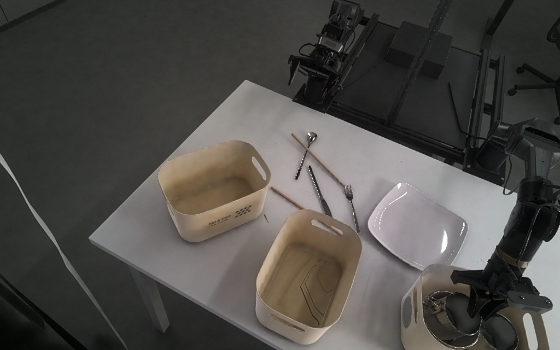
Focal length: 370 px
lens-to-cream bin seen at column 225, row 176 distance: 1038 millimetres
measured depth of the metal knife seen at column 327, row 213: 1018 millimetres
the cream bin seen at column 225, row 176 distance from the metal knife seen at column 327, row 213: 298 millimetres
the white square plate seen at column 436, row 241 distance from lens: 1001 millimetres
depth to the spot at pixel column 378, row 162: 1167 millimetres
